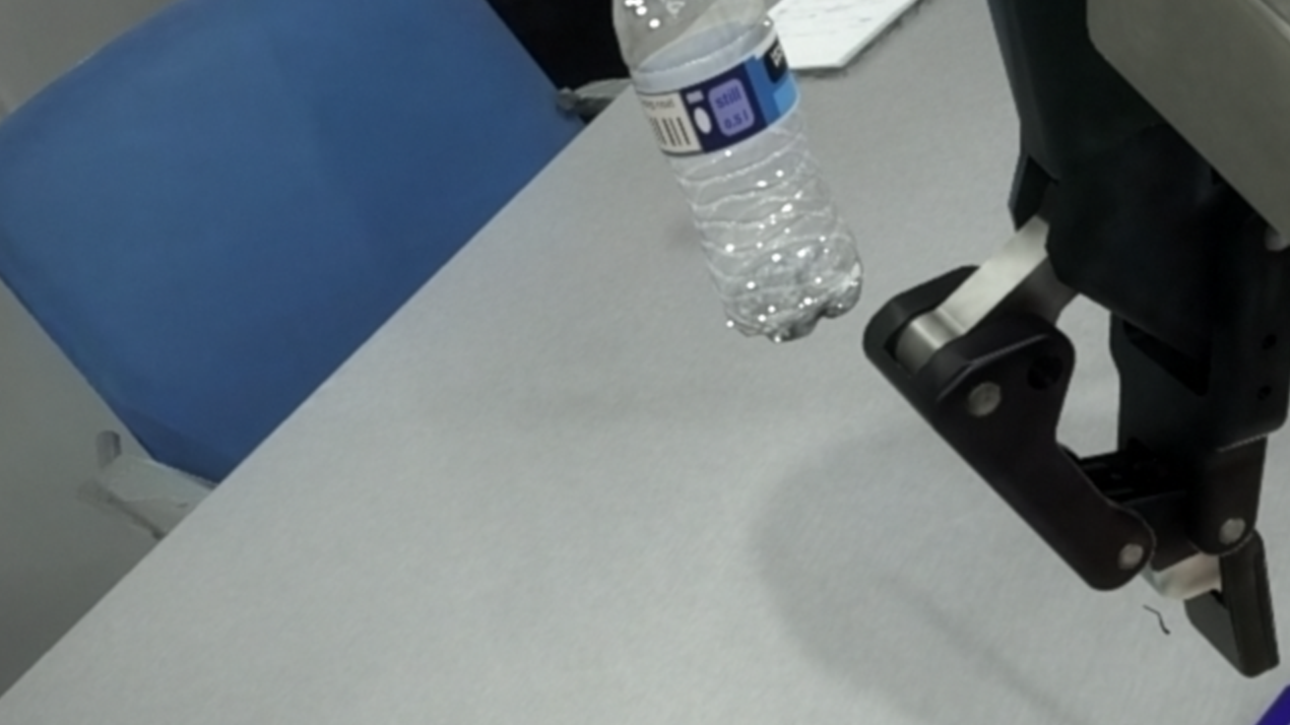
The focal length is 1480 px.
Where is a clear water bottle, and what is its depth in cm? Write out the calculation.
Pixel: (746, 133)
Endpoints: (663, 154), (800, 99)
Apparent size = √((800 - 663)² + (154 - 99)²) = 148 px
Actual size ≈ 6.1 cm
Distance = focal length · actual size / apparent size = 1480 · 6.1 / 148 = 61.0 cm
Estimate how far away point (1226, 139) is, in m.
0.12
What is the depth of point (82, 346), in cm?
105.1
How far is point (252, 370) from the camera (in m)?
1.13
